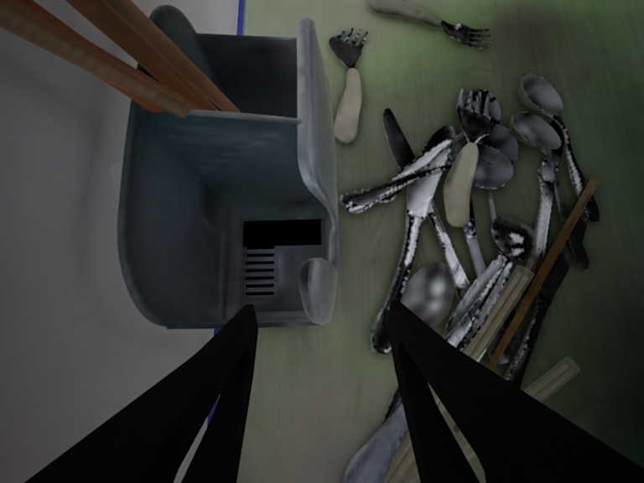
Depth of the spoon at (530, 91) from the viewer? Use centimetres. around 29.4 centimetres
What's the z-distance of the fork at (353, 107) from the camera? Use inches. around 11.1 inches
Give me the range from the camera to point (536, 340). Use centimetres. around 23.4 centimetres
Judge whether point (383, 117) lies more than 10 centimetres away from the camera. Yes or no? yes
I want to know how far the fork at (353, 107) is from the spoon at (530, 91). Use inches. around 7.4 inches
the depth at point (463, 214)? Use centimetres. around 24.5 centimetres
